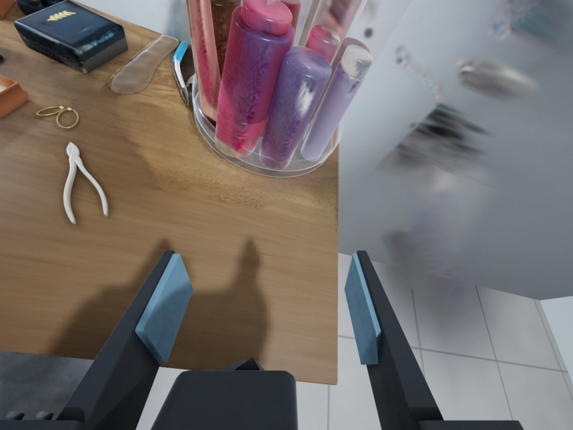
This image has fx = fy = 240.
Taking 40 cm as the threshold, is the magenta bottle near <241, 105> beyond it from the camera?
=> no
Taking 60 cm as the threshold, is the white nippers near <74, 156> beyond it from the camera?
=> no
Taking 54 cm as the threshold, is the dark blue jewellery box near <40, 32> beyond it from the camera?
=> no
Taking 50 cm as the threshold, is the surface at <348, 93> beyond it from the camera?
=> no
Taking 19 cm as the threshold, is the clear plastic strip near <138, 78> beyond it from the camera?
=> yes
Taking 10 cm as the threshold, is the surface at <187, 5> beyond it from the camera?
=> yes
